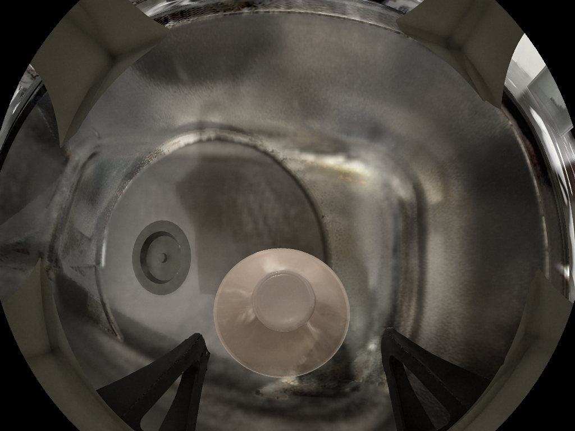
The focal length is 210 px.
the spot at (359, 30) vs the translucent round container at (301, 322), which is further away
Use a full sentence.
Of the spot at (359, 30) and the translucent round container at (301, 322), the one farther from the camera is the translucent round container at (301, 322).
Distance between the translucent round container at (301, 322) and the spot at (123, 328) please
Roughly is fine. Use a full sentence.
distance from the translucent round container at (301, 322) to the spot at (123, 328) is roughly 21 cm
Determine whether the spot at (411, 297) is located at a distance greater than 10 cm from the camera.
Yep
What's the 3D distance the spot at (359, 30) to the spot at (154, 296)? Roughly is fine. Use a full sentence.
The distance separating the spot at (359, 30) and the spot at (154, 296) is roughly 30 cm.
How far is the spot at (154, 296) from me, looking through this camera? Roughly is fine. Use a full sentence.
Relative to the camera, the spot at (154, 296) sits at a depth of 18 cm.
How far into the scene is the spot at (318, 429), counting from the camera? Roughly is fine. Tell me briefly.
The scene depth at the spot at (318, 429) is 13 cm.
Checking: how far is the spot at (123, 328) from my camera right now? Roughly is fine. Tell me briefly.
The spot at (123, 328) is at a depth of 17 cm.
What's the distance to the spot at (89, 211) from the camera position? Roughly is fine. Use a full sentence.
Along the camera's viewing axis, the spot at (89, 211) is 21 cm out.
